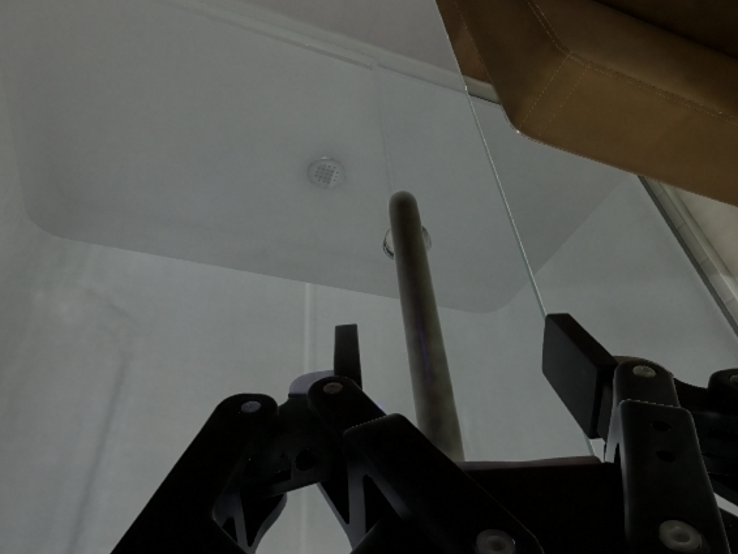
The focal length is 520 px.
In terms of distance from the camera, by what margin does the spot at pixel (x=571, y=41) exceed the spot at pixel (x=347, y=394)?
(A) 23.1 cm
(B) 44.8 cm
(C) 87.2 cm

(B) 44.8 cm

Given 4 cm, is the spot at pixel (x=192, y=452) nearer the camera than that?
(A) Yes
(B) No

(B) No

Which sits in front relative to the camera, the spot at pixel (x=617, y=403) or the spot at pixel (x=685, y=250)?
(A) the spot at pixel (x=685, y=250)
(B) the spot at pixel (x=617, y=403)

(B) the spot at pixel (x=617, y=403)

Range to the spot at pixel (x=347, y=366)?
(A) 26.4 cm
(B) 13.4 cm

(B) 13.4 cm

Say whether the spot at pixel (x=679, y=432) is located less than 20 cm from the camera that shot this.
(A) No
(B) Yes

(B) Yes

